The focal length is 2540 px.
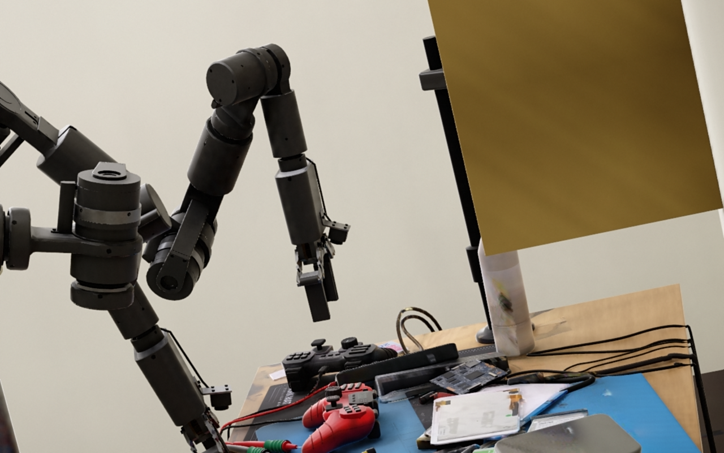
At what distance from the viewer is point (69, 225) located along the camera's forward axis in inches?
103.13

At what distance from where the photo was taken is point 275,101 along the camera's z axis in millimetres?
3302

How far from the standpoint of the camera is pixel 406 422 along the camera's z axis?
325.6 centimetres

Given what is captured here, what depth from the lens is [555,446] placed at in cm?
261.6

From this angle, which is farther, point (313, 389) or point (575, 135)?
point (313, 389)

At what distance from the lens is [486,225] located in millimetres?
2312

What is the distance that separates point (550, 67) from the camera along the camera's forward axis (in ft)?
7.456

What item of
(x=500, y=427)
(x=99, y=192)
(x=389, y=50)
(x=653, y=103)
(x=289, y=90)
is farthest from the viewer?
(x=389, y=50)

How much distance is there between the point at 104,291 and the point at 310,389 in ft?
3.064

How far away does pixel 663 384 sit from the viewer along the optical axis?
3.175 metres

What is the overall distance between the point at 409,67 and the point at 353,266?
0.445 meters

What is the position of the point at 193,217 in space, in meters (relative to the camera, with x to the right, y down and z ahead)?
(-0.226, -0.012, 3.397)

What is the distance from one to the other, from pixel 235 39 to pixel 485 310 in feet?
6.053

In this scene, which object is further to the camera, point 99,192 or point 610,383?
point 610,383

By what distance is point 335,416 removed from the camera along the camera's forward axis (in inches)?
126.02

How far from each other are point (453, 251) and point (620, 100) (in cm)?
306.3

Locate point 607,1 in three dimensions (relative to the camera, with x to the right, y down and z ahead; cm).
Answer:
(21.8, -19.9, 225.4)
